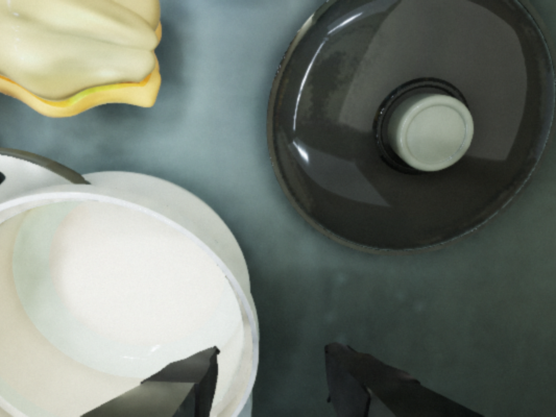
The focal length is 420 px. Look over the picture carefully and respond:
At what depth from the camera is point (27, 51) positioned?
115 millimetres

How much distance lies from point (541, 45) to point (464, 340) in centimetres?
13.7

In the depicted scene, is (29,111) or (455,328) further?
(455,328)

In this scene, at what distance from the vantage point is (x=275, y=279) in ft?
0.65

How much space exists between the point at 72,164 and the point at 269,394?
151 mm

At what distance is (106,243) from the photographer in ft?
0.61

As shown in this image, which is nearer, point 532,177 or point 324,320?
point 532,177

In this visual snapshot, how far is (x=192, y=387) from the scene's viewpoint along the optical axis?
0.326 feet

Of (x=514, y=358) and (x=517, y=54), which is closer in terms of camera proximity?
(x=517, y=54)

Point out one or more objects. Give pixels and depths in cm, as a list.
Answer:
- dark pot lid (347, 142): 16.1 cm

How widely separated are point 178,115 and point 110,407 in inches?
4.56

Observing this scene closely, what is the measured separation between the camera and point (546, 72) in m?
0.16

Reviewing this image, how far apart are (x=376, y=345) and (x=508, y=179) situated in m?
0.10

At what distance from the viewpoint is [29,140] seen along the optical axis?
0.17 meters

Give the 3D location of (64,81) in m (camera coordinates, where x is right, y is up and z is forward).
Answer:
(-0.065, 0.039, 0.125)

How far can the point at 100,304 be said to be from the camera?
19.6 cm

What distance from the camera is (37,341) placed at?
0.606 feet

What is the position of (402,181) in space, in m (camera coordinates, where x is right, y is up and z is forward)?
(0.048, 0.010, 0.167)
